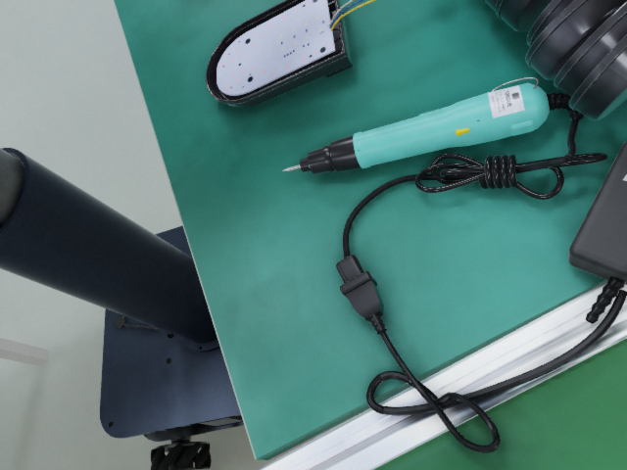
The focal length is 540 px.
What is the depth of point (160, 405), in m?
1.159
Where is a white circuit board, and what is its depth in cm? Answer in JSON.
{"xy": [301, 43], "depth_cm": 59.2}
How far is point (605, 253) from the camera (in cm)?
39.0
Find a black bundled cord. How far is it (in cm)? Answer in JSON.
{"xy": [494, 167], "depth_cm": 45.4}
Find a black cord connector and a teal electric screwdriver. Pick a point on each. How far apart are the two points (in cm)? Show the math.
Black cord connector: at (363, 293), depth ~ 46.3 cm
Teal electric screwdriver: at (518, 108), depth ~ 45.3 cm
Offset across the image ~ 20.5 cm
Depth offset = 46.3 - 45.3 = 1.0 cm
Distance = sqrt(offset across the image**2 + depth offset**2) = sqrt(20.5**2 + 1.0**2) = 20.5 cm
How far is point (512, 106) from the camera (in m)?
0.454
